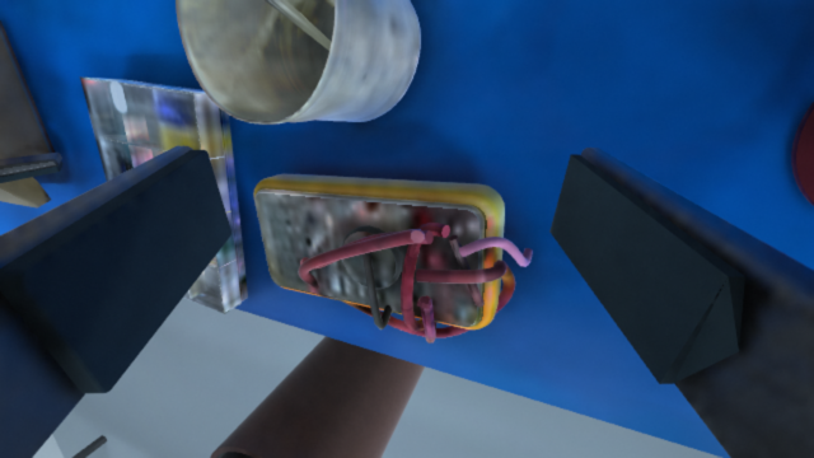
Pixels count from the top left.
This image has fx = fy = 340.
Question: Operator question: is the spoon located at (291, 13) to the gripper's left in this view? Yes or no?
Answer: yes

Question: fingers to the red cable located at (410, 319) how far
Reply in plain English.
Answer: The red cable located at (410, 319) lies roughly 13.6cm from the fingertips.

Question: Camera distance of the spoon located at (291, 13)? Reply in plain English.
Answer: Measured from the camera, the spoon located at (291, 13) is 16.3cm away.

Question: what in-plane offset gets the end effector aligned with the point at (354, 45) in the wrist cam view
Reply in plain English.
Answer: The lateral and vertical move bringing the gripper in line with the point at (354, 45) is 1.6cm to the left and 2.6cm up.

Question: Does reaching the point at (319, 190) mean moving the hand left or right? Reply in plain English.
Answer: The lateral correction needed for the point at (319, 190) is to the left.

Question: What's the lateral misalignment of the point at (296, 457) relative to the jaws? Reply in plain English.
Answer: Centering the tool tip on the point at (296, 457) calls for a sideways translation of 10.9cm to the left.

Question: Ignoring left-right and up-down, how far ahead of the fingers along the approach axis is the point at (354, 45)? Reply in plain English.
Answer: For the fingertips to be even with the point at (354, 45), the arm must advance 8.5cm.

Question: Vertical offset of the spoon located at (291, 13) w.r.t. gripper axis, gripper frame. Reply in plain English.
Answer: In the tool frame, the up-or-down offset from the tool line to the spoon located at (291, 13) is 3.8cm up.

